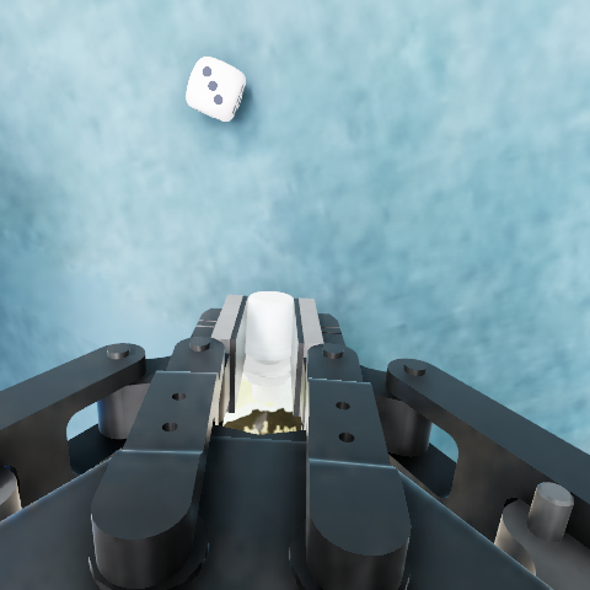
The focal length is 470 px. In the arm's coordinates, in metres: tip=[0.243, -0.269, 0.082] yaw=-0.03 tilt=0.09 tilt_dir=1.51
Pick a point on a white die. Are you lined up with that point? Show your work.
White die: pixel (221, 86)
Going straight down, the gripper lands at: (269, 325)
Error right in the image ~ -0.021 m
Error up in the image ~ 0.078 m
Image right, in the arm's axes = (cos(yaw), sin(yaw)) = (cos(-0.03), sin(-0.03)) = (1.000, -0.030)
Image up, in the arm's axes = (-sin(yaw), cos(yaw)) = (0.030, 1.000)
Move = error right * image right + error up * image up = -0.021 * (1.000, -0.030) + 0.078 * (0.030, 1.000) = (-0.019, 0.079) m
Target = tip + move = (0.243, -0.269) + (-0.019, 0.079) = (0.224, -0.190) m
Distance to move = sqrt((-0.019)**2 + 0.079**2) = 0.081 m
Lined up (within 0.02 m)? 0.081 >= 0.02, so no
